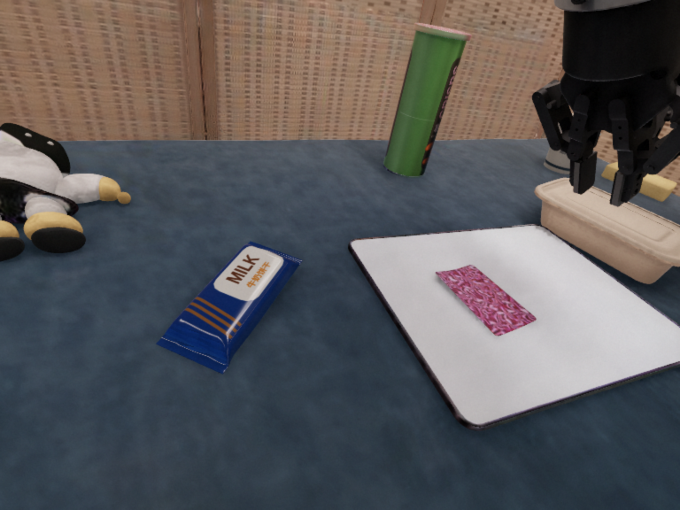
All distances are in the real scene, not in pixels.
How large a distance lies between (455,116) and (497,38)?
0.651ft

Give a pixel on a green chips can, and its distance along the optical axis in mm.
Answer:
(421, 127), 547 mm

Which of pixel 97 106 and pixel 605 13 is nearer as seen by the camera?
pixel 605 13

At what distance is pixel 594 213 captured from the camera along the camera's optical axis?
0.479 meters

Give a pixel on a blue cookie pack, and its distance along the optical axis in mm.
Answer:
(209,327), 267 mm

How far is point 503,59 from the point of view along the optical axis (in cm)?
96.6

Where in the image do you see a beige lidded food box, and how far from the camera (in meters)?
(631, 254), 0.444 meters

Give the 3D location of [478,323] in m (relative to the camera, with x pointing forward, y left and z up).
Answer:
(0.336, -0.125, -0.062)

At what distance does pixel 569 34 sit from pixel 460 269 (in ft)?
0.725

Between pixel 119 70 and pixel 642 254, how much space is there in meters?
0.960

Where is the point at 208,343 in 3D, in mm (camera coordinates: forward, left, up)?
(264, 93, -63)

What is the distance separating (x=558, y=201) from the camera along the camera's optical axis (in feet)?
1.615

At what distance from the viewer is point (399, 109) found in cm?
55.4

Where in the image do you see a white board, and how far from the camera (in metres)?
(622, 338), 0.352 metres

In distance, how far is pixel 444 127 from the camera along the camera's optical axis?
1018 millimetres

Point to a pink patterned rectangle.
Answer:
[487, 309]

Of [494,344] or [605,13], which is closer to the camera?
[605,13]

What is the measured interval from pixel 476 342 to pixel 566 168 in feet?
1.923

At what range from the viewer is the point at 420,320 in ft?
1.070

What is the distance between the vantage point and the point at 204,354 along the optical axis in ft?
0.870

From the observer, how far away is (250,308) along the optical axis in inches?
11.21

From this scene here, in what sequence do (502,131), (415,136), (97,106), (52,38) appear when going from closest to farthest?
(415,136) < (52,38) < (97,106) < (502,131)
